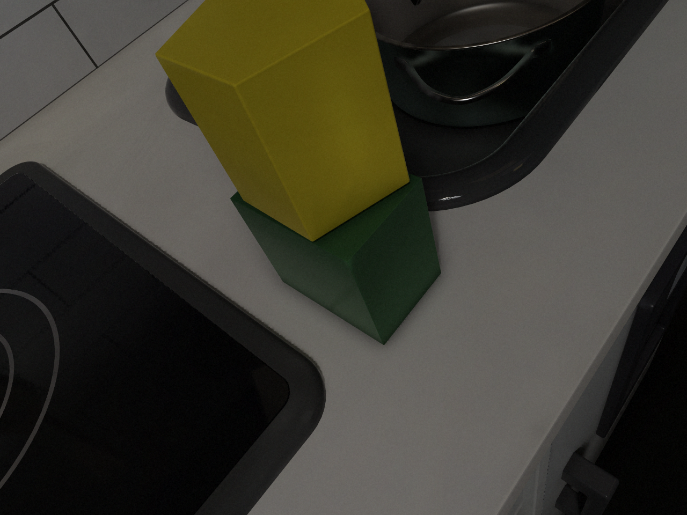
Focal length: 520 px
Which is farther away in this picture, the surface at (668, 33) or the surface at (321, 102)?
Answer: The surface at (668, 33)
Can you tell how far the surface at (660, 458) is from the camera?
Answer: Around 58.3cm
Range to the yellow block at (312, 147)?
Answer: Around 9.4cm
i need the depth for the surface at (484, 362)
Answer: Around 12.3cm
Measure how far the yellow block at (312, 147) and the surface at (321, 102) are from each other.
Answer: Around 0.9cm
